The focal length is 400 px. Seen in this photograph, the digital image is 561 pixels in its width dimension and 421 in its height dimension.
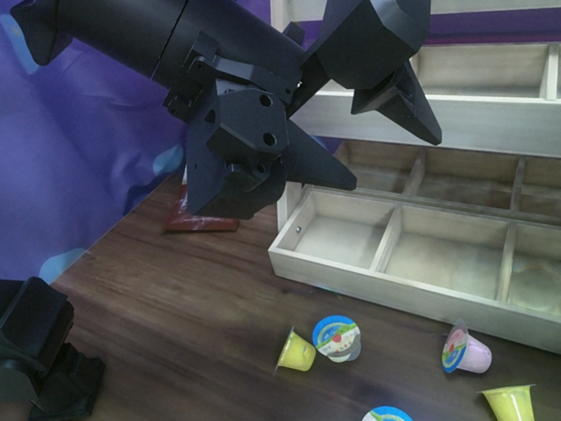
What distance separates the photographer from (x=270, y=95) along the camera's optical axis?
170mm

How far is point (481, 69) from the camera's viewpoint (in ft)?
1.433

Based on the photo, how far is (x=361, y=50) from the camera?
159mm

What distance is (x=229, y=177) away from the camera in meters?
0.166

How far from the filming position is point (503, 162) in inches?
22.62

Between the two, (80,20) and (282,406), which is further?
(282,406)

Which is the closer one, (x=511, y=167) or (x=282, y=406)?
(x=282, y=406)

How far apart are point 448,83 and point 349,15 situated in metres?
0.355

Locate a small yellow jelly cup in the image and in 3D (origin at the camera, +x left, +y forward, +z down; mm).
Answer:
[519,398], at (-202, 338, 159)

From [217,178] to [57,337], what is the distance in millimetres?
305

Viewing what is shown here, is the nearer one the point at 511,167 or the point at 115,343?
the point at 115,343

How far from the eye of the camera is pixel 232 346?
46.8 cm

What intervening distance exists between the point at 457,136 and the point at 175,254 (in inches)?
16.79

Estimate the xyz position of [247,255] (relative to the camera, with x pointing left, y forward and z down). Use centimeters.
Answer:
(4.7, 57.9, 6.5)

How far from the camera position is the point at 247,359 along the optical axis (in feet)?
1.482

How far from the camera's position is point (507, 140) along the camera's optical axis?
347 mm

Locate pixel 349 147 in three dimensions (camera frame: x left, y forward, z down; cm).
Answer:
(-11.7, 68.2, -10.8)

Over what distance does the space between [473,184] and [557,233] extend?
0.547ft
